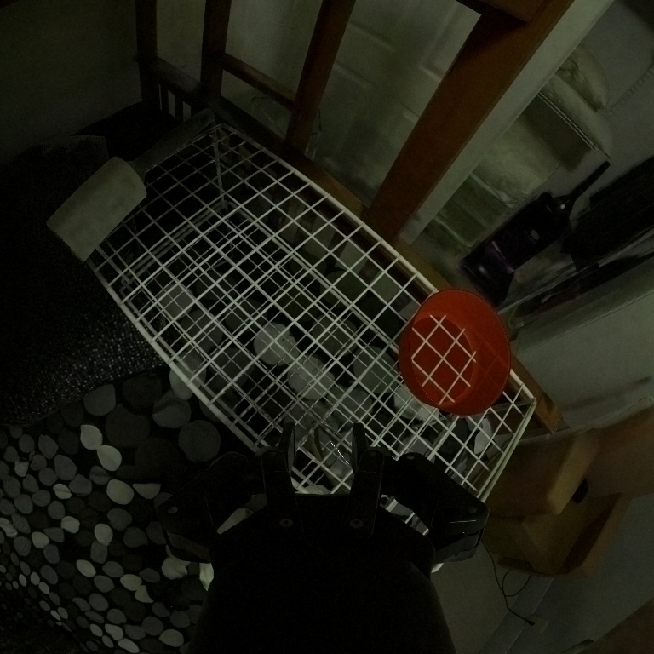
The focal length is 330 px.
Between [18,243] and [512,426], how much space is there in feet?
3.84

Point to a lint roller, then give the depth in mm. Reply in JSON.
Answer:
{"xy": [110, 184], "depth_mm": 261}

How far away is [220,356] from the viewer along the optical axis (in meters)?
0.62

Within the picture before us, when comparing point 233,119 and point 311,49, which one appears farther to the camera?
point 233,119

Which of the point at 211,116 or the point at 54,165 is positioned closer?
the point at 211,116

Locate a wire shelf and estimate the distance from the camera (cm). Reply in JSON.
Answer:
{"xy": [237, 432], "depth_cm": 27.4}

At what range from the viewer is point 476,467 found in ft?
4.99

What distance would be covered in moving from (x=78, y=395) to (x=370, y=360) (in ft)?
1.91

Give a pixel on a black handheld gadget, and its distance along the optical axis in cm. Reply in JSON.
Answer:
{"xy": [538, 231], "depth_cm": 155.7}

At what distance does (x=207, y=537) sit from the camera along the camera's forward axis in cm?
10.8

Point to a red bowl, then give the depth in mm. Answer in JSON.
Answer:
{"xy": [484, 384], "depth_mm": 317}

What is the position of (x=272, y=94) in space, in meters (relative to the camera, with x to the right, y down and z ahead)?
(-0.122, -0.525, 0.624)

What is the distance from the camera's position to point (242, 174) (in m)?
1.77

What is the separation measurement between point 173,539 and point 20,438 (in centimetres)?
66.9

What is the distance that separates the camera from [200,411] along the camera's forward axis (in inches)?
22.18

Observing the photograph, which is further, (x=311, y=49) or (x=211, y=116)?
(x=311, y=49)

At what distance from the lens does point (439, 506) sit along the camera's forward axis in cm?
11.6

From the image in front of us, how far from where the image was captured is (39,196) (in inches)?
18.46

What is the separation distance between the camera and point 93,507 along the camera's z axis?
1.541 ft

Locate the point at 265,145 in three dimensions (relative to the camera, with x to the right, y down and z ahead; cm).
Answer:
(-14.0, -41.2, 67.3)

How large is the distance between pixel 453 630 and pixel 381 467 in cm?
194.0
